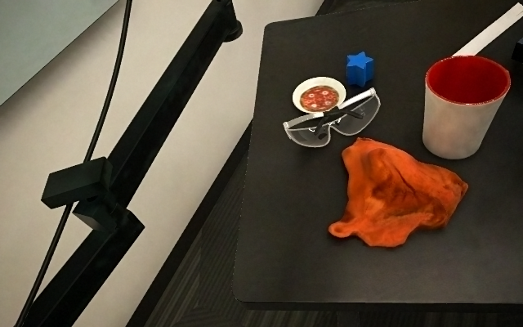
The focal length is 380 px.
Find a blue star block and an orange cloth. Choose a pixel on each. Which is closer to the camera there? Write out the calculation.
Blue star block: pixel (357, 73), depth ≈ 62.0 cm
Orange cloth: pixel (434, 193), depth ≈ 46.4 cm
Comparison: 46.4 < 62.0
Closer to the camera: orange cloth
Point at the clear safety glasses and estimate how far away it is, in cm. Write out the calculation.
Position in the image: (366, 111)
Edge pixels: (291, 139), (380, 104)
Apparent span = √((380 − 291)² + (139 − 104)²) = 96 px
Actual span ≈ 14.0 cm
Distance = focal length × actual span ÷ apparent span = 380 × 14.0 ÷ 96 = 55.4 cm
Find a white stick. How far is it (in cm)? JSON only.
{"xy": [492, 30], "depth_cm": 64.5}
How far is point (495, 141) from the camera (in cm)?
51.5
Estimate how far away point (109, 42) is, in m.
0.929
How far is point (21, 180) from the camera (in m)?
0.808
